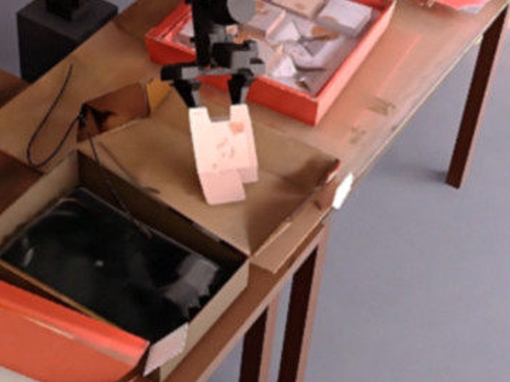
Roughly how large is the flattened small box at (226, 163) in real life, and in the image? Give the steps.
Real size ~ 15.3 cm
Opposite edges: (219, 116), (232, 201)
Apparent size = sqrt((232 - 219)**2 + (201 - 116)**2) = 86 px
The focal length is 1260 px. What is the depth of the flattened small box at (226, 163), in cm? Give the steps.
Distance from the camera = focal length * real size / apparent size = 1260 * 15.3 / 86 = 224.2 cm
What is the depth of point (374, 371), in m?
2.890
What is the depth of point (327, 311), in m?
2.989
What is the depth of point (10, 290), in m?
1.880
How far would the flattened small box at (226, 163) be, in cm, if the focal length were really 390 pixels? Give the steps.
Distance from the camera = focal length * real size / apparent size = 390 * 15.3 / 86 = 69.4 cm
